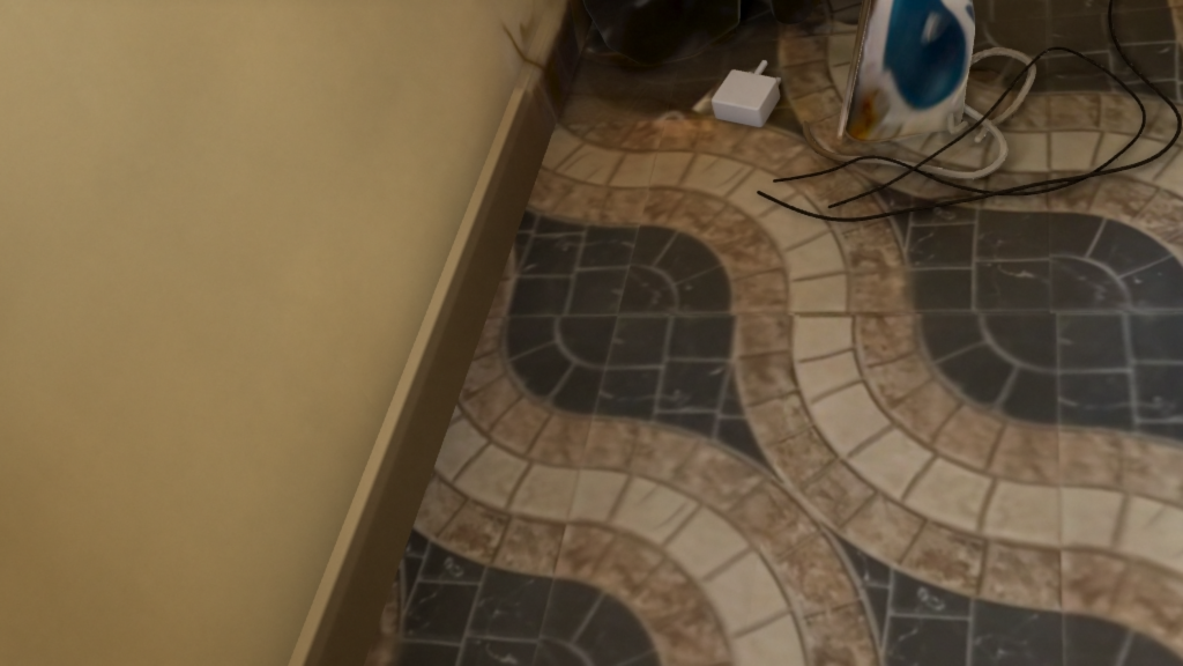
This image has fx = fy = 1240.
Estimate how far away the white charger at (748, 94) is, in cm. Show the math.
Physical size ≈ 7.9 cm
Endpoints: (731, 122), (767, 63)
Size in pixels = sqrt((767 - 731)^2 + (122 - 63)^2) = 69 px
Depth = focal length * physical size / size in pixels = 1240 * 7.9 / 69 = 142.0 cm
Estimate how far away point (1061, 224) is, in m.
1.143
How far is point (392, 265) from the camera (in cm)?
110.5
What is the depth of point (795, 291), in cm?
117.6
